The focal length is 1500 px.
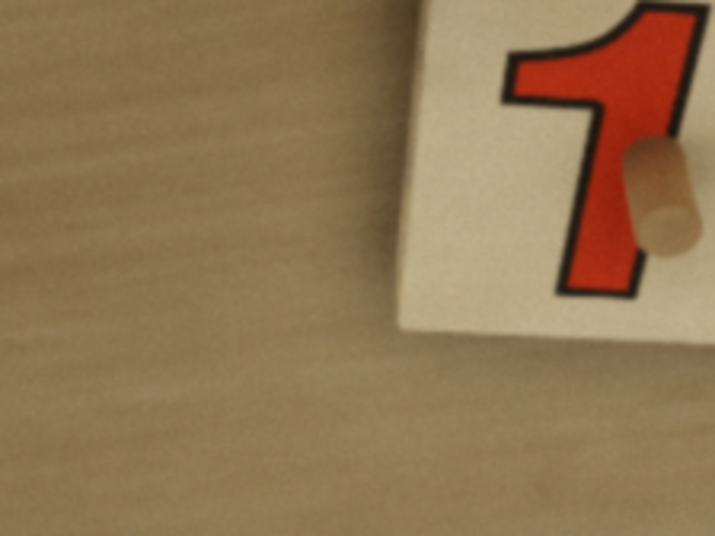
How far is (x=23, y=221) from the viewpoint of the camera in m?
0.184

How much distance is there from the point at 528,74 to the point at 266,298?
0.178ft

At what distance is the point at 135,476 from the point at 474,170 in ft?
0.264

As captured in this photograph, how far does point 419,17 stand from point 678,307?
4.6 cm

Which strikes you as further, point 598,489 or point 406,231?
point 598,489

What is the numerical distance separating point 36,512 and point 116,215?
2.31 inches

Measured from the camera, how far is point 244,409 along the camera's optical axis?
0.675 feet

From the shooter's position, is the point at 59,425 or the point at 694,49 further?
the point at 59,425

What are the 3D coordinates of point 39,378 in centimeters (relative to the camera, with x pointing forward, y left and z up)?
(20.2, 4.2, -1.5)

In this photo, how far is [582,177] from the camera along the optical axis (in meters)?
0.161

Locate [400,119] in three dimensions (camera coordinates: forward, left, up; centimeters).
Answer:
(17.3, -0.5, 1.7)

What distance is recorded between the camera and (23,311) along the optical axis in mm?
194

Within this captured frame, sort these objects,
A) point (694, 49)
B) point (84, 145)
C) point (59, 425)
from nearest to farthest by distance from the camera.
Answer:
point (694, 49)
point (84, 145)
point (59, 425)

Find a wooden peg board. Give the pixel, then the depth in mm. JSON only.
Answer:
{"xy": [560, 36], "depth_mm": 150}

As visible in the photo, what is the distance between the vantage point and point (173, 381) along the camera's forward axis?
0.202 meters

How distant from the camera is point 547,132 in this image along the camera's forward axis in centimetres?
15.7

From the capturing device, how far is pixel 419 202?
0.164m

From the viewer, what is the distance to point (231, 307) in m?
0.193
